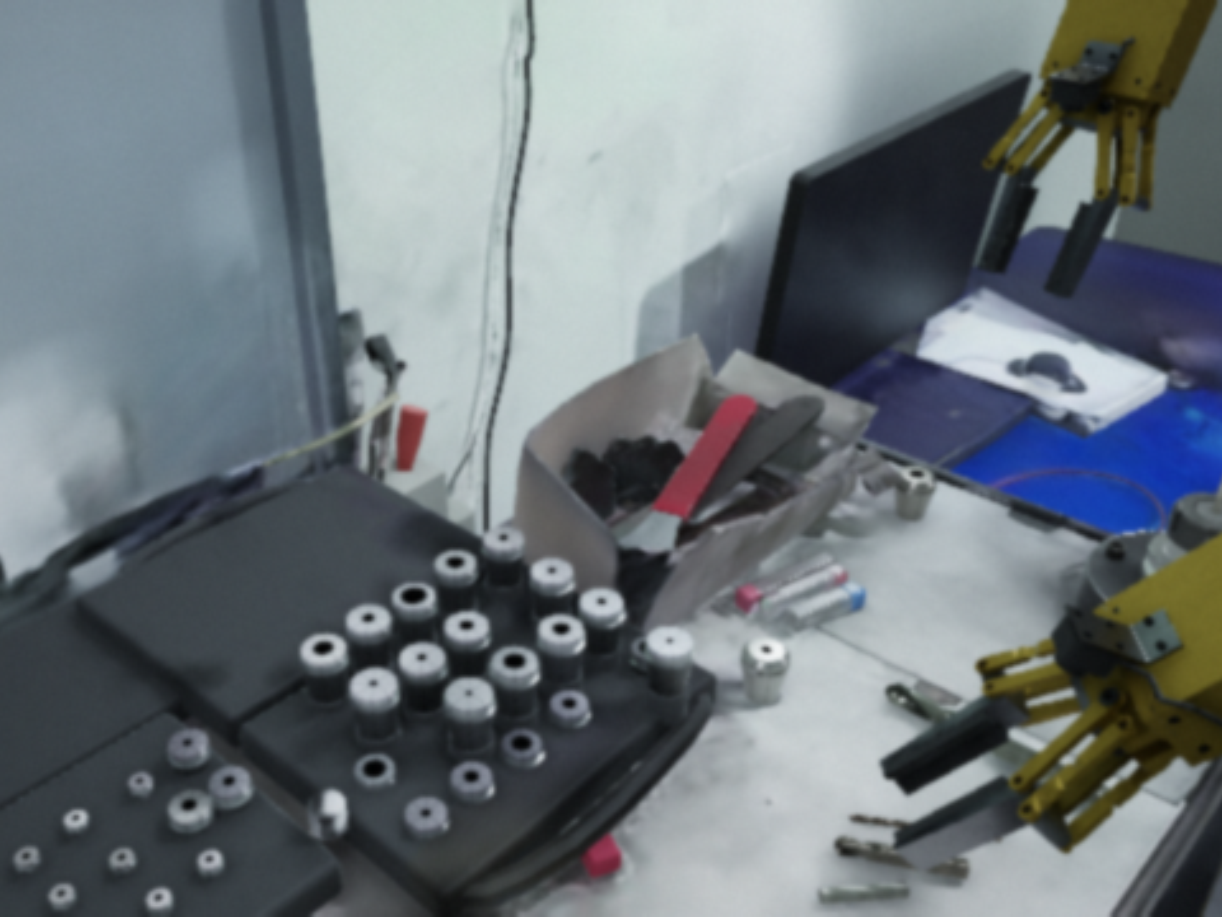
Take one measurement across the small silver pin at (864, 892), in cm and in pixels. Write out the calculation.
True size ≈ 5.2 cm
Edges: (817, 896), (911, 890)
Size in pixels = √((911 - 817)² + (896 - 890)²) = 94 px
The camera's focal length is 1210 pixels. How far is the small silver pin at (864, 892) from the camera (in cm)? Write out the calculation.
Depth = focal length × true size / size in pixels = 1210 × 5.2 / 94 = 66.9 cm
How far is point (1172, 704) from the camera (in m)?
0.546
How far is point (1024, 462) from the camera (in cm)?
163.2
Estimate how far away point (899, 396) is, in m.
1.755
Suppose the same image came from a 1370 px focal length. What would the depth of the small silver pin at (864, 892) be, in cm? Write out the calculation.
Depth = focal length × true size / size in pixels = 1370 × 5.2 / 94 = 75.8 cm
